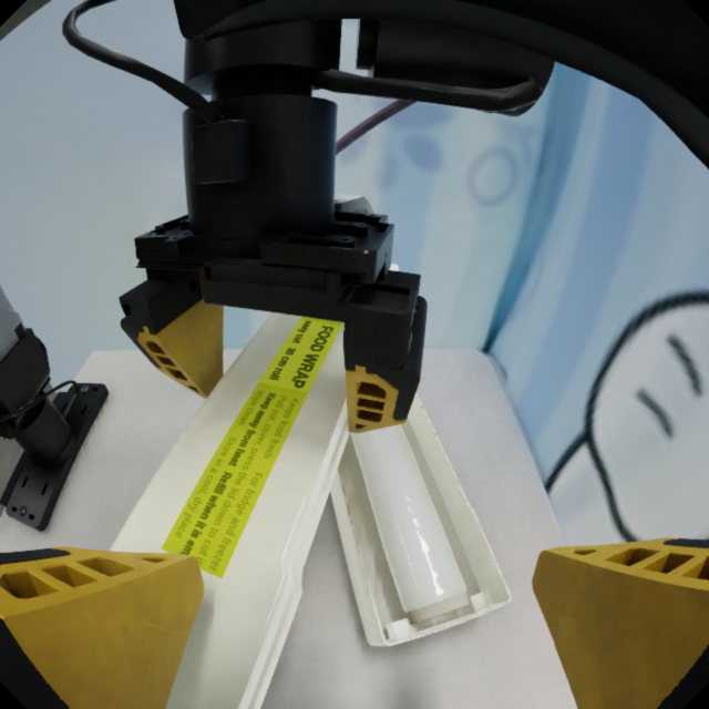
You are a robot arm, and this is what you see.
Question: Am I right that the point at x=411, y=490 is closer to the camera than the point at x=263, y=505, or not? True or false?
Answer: False

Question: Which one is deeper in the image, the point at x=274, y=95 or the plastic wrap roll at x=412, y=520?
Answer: The plastic wrap roll at x=412, y=520

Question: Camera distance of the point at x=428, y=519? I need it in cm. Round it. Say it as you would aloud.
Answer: Nineteen centimetres

